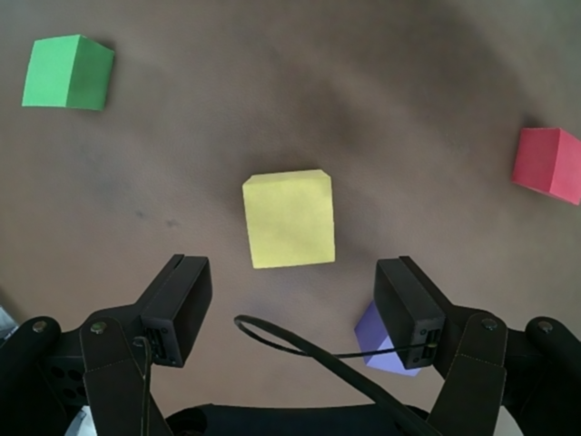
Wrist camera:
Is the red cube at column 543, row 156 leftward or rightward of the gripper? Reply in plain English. Aligning the TCP with the red cube at column 543, row 156 requires a shift to the right.
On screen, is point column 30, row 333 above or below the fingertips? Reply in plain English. Point column 30, row 333 appears below the fingertips in the camera image.
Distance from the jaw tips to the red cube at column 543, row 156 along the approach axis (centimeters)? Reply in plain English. In the pointing direction, the distance still to close between the jaws and the red cube at column 543, row 156 is 9.3 centimeters.
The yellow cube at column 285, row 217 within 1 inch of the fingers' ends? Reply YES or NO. NO.
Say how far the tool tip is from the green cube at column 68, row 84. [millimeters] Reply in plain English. The gap between the jaw tips and the green cube at column 68, row 84 is about 221 millimeters.
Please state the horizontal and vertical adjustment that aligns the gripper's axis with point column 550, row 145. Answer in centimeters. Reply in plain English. Aligning the claw with point column 550, row 145 in the tool frame takes 23.9 centimeters right and 6.7 centimeters up.
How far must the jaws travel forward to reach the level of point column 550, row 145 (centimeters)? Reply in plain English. Along the gripper's pointing direction, point column 550, row 145 lies ahead of the fingertips by 8.6 centimeters.
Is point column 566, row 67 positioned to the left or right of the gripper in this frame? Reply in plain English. To bring the tool in line with point column 566, row 67, nudge it right.
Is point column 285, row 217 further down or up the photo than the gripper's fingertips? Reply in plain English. In the photo, point column 285, row 217 appears further up.
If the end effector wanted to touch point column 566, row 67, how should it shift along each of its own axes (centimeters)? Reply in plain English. In the end effector's frame, the offset from the fingertips to point column 566, row 67 is 33.1 centimeters right, 17.1 centimeters up and 13.8 centimeters forward.
